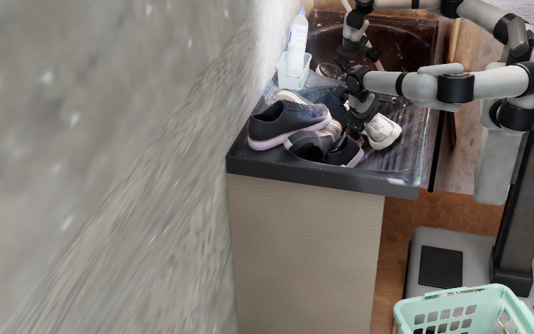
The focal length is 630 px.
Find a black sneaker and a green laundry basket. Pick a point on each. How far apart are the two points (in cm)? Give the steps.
Black sneaker: pixel (293, 120), depth ≈ 179.6 cm
Green laundry basket: pixel (501, 295), depth ≈ 188.8 cm
Gap across the image ≈ 81.7 cm
Depth gap = 188.8 - 179.6 = 9.2 cm
Straight-line distance = √(gap across the image² + depth gap²) = √(81.7² + 9.2²) = 82.2 cm
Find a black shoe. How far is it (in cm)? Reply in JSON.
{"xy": [309, 147], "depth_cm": 190.2}
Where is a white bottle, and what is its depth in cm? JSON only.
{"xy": [290, 62], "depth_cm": 207.4}
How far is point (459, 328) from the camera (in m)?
1.955
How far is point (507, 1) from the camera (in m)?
2.344
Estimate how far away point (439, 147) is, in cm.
275.8
